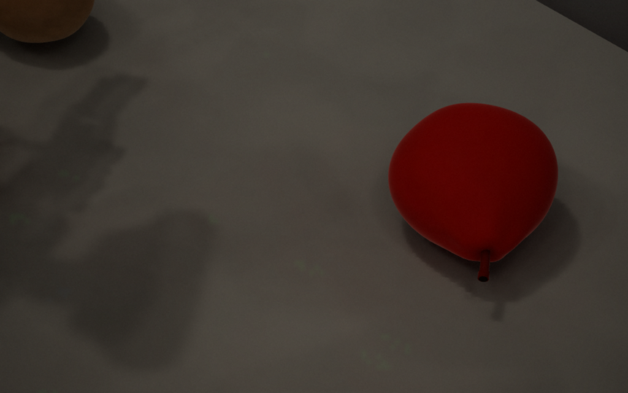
<question>Please tell me the depth of the spot at (65, 298) as seen from the camera. Report lengths in centimetres.</question>
<answer>roughly 100.7cm</answer>
<question>Camera distance of the spot at (158, 165), in centimetres?</question>
<answer>roughly 108.5cm</answer>
<question>Quick one: depth of the spot at (583, 298), in centimetres?</question>
<answer>roughly 101.2cm</answer>
<question>How far from the camera would you say the spot at (106, 331) is, in centimetres?</question>
<answer>roughly 99.1cm</answer>
